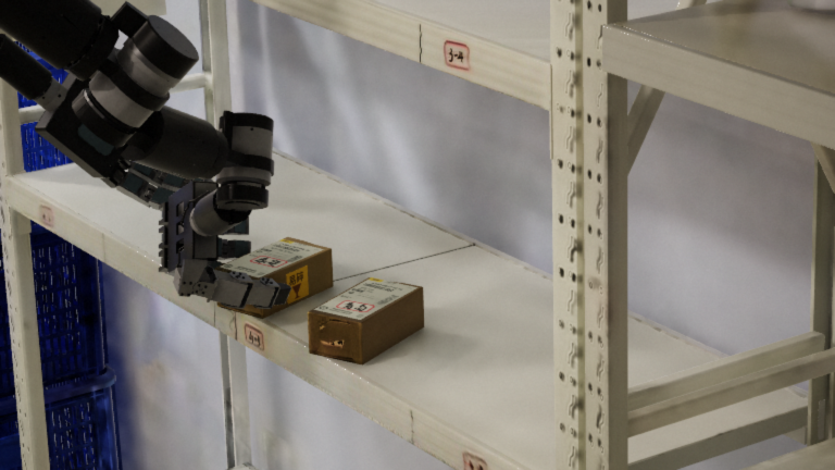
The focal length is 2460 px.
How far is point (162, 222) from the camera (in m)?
3.209
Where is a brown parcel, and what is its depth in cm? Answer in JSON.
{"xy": [368, 328], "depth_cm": 304.4}
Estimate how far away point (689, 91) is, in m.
2.352
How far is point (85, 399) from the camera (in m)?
4.602
